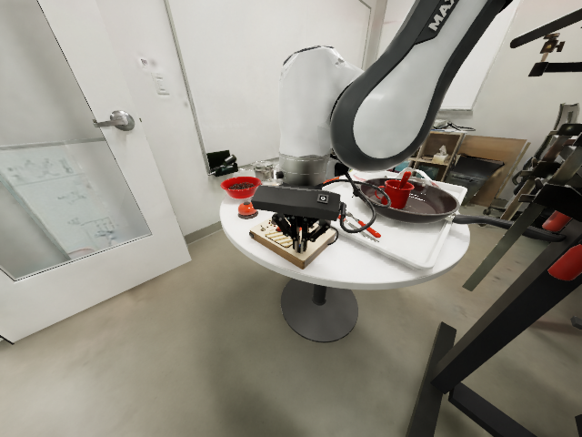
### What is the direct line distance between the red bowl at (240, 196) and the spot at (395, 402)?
106.5 cm

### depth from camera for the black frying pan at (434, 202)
68.5 cm

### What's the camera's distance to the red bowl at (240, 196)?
71.9 cm

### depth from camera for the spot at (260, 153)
184.3 cm

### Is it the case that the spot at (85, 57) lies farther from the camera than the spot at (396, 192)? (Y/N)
Y

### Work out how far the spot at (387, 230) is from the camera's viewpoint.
55.2 cm

